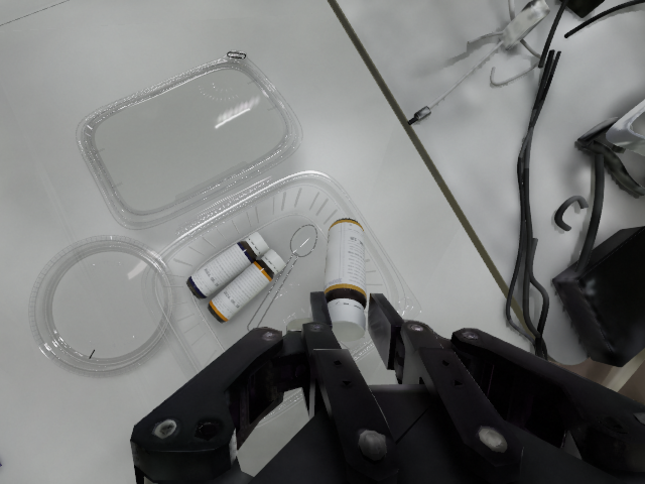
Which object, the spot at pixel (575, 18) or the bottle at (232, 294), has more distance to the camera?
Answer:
spot at pixel (575, 18)
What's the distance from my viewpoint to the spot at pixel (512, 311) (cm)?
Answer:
35.2
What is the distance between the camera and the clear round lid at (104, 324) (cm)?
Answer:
26.9
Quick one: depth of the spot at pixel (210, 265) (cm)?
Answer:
27.4
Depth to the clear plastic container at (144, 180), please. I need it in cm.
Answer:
26.6
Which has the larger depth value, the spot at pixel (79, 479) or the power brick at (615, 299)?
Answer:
power brick at (615, 299)
